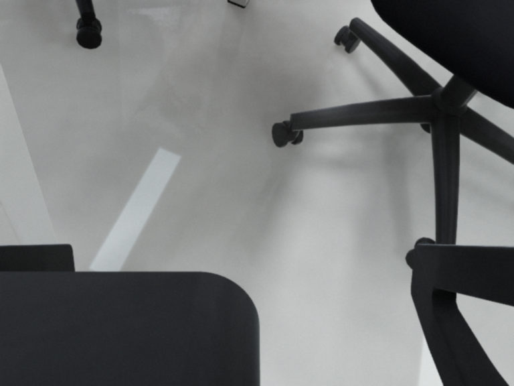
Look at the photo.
[request] From the tips of the fingers, how far is it to the spot at x=21, y=214 in centimeters? Use a full sentence.
[reply] The separation between the fingertips and the spot at x=21, y=214 measures 41.6 cm.
[request] With respect to the gripper, is the spot at x=19, y=229 located on the left or on the right? Use a full sentence.
[reply] The side of the gripper that the spot at x=19, y=229 is on is the left.
